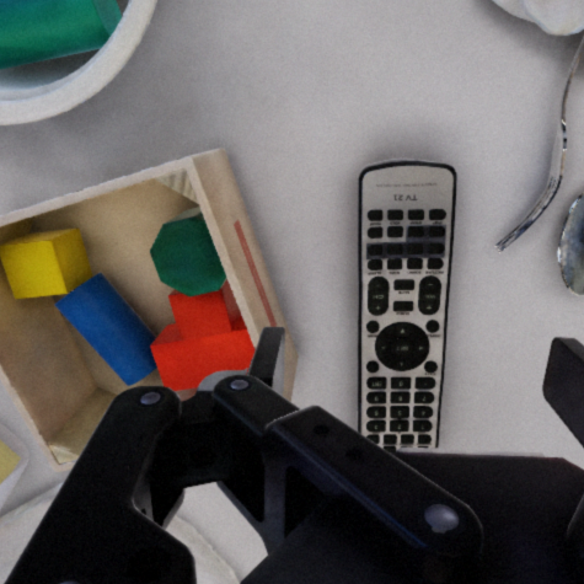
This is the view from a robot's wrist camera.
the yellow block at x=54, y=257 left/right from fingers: 16.8 centimetres left
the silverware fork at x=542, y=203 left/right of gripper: right
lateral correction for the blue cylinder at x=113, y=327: left
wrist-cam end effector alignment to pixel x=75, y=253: 16.7 centimetres left / 0.6 centimetres up
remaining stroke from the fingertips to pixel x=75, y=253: 10.1 centimetres
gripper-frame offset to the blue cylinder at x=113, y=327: 14.5 centimetres left / 3.1 centimetres down / 8.6 centimetres forward
